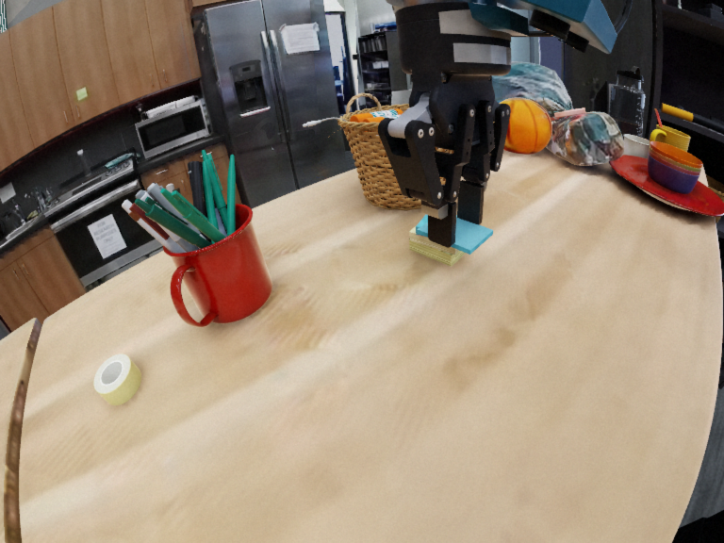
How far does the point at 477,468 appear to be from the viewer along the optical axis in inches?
5.90

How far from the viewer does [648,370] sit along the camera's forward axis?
0.547 feet

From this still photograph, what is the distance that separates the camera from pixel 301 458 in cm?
16.8

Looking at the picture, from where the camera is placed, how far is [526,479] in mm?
137

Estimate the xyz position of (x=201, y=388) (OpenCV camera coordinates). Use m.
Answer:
(-0.124, 0.091, 0.215)

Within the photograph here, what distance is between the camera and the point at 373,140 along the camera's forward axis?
0.341 metres

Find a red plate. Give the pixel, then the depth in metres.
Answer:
(712, 207), 0.302 metres

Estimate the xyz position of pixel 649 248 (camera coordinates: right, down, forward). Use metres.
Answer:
(0.351, -0.028, 0.278)

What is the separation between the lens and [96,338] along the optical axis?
26.9 cm

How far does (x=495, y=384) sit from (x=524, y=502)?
8.3 cm

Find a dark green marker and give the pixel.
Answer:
(182,233)

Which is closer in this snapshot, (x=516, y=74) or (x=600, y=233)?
(x=600, y=233)

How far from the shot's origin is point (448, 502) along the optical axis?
137mm

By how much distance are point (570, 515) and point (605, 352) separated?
0.424 feet

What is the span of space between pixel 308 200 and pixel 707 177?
1609 mm

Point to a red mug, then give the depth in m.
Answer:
(209, 278), 0.237 m

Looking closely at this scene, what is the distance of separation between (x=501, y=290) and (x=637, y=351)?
134 millimetres

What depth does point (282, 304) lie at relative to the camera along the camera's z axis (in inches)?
11.21

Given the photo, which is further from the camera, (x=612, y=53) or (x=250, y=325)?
(x=612, y=53)

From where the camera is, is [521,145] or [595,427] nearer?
[595,427]
